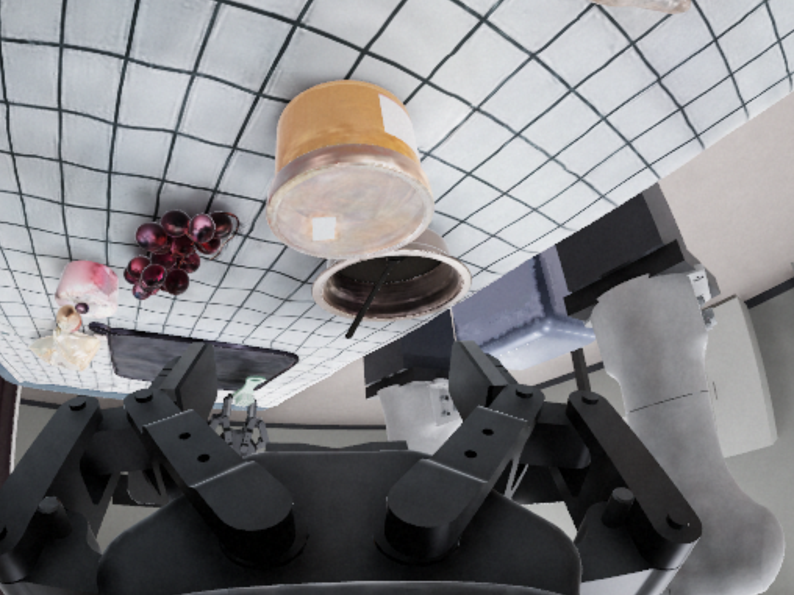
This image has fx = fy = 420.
You're looking through the wrist camera. How would you move to aim straight at the plastic jar at (350, 122) (inches)? Tell me briefly. 0.4in right and 3.6in up to line up with the plastic jar at (350, 122).
how far left-right is the pink cake at (83, 278) relative to the hand
In inches, please. Tell me briefly. Just about 9.0in left.
How much do the fingers need to go left or right to get in line with the surface at (591, 227) (inches)? Tell me briefly. Estimate: 12.6in right.
need to line up on the surface at (711, 509), how much each way
In inches, please. Tell me briefly. You'd go 14.9in right and 8.2in down.
